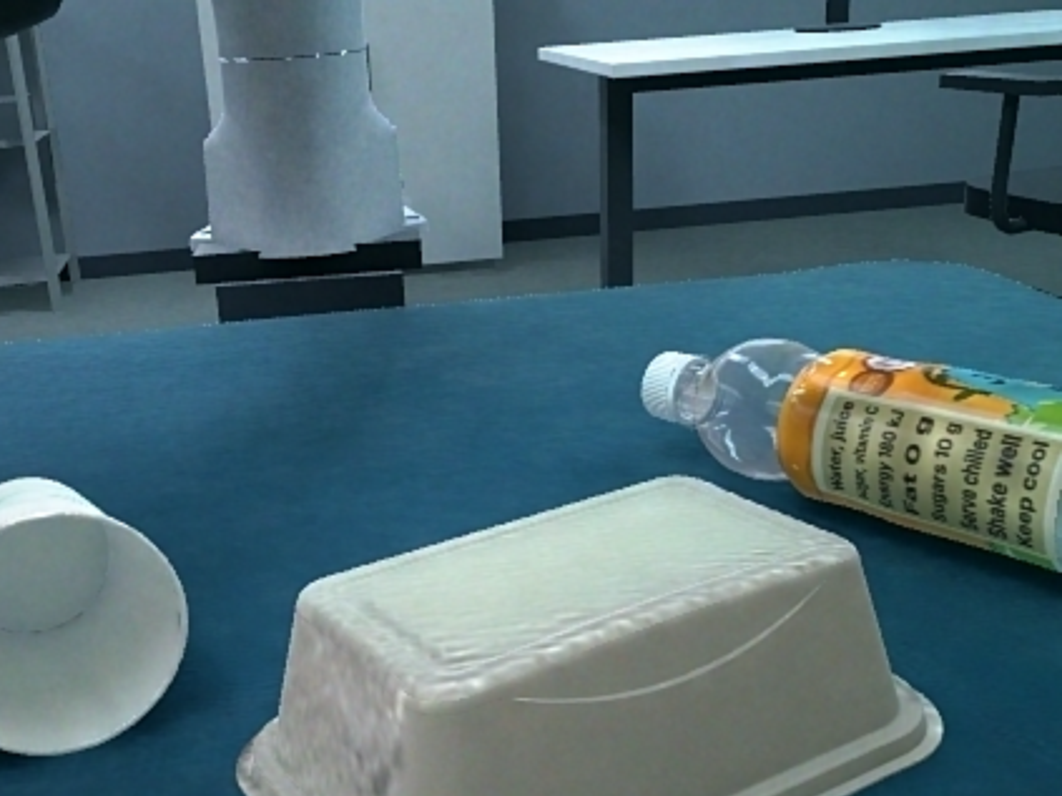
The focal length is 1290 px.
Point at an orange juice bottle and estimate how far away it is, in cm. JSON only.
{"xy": [772, 410], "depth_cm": 49.3}
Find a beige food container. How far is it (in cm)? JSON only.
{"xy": [598, 704], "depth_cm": 30.3}
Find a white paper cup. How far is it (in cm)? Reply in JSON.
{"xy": [16, 669], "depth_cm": 41.6}
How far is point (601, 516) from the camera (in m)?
0.378
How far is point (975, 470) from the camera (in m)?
0.429
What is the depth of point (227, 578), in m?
0.479
